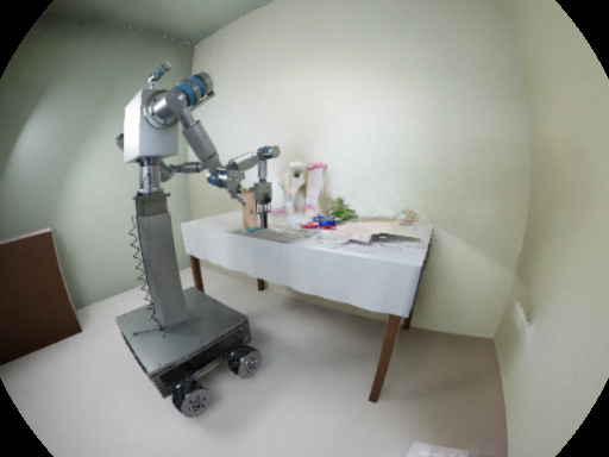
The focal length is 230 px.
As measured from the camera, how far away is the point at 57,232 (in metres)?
1.165

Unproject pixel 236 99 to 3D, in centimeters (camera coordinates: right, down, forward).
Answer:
(-61.3, -115.7, 181.7)

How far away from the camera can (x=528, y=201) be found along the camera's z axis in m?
0.910

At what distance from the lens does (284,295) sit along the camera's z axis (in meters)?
1.955

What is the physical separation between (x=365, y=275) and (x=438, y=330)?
42.12 inches

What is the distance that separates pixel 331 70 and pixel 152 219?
56.37 inches

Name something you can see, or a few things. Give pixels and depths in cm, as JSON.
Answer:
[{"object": "cream wrapped bouquet", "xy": [297, 175], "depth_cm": 152.7}, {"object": "pink bouquet wrap", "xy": [316, 185], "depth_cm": 143.2}, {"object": "beige wrapping sheet", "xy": [380, 226], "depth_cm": 106.9}]

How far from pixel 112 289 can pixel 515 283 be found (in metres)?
3.215

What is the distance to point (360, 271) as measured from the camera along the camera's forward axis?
0.777m

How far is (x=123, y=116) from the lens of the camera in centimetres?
154.8

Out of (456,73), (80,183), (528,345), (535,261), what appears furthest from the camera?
(80,183)

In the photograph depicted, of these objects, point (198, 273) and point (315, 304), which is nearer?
point (198, 273)

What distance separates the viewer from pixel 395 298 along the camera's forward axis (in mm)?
731

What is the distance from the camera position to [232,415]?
2.589ft

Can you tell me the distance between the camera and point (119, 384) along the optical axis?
787 millimetres

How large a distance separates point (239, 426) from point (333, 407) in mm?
438

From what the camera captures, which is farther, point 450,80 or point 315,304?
point 315,304

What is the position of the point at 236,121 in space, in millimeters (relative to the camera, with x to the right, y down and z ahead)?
(-605, -942, 1863)
